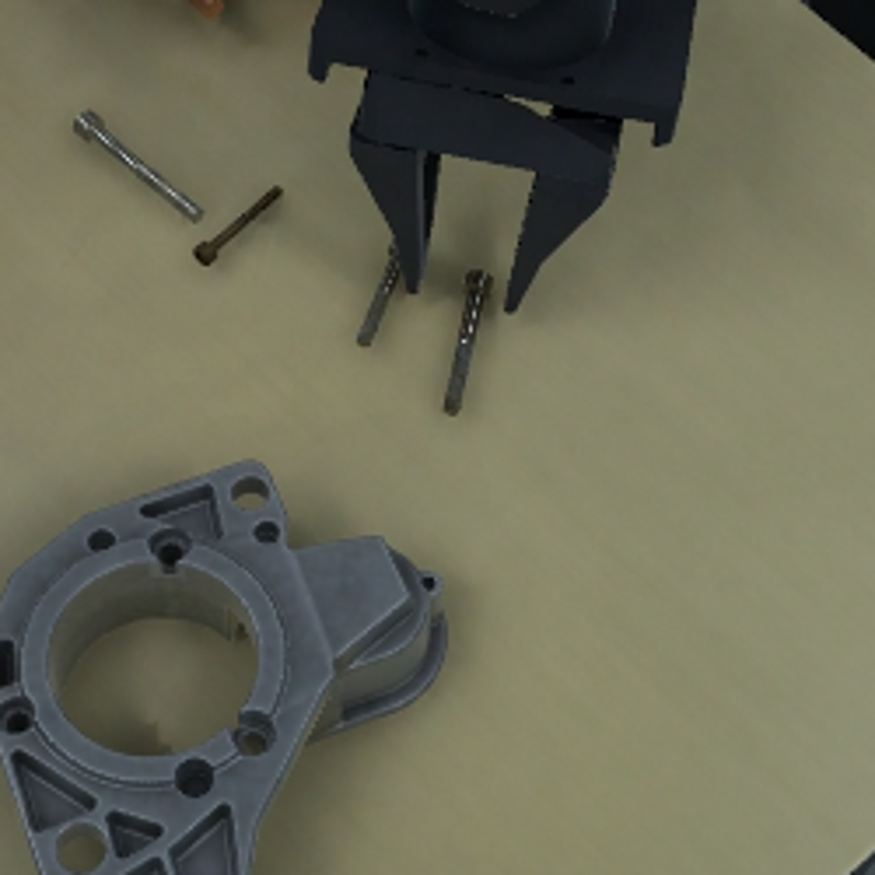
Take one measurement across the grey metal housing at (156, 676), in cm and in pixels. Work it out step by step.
Physical size ≈ 9.3 cm
Opposite edges: (10, 574), (290, 770)
Size in the image = √((290 - 10)² + (770 - 574)²) = 342 px
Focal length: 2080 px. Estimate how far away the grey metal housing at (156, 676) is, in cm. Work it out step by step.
Distance = focal length × physical size / size in the image = 2080 × 9.3 / 342 = 56.6 cm
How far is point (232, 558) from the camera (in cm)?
56.5
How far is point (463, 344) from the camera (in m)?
0.638
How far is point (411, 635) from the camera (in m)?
0.565
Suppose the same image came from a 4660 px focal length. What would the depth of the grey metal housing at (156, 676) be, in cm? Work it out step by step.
Distance = focal length × physical size / size in the image = 4660 × 9.3 / 342 = 126.7 cm
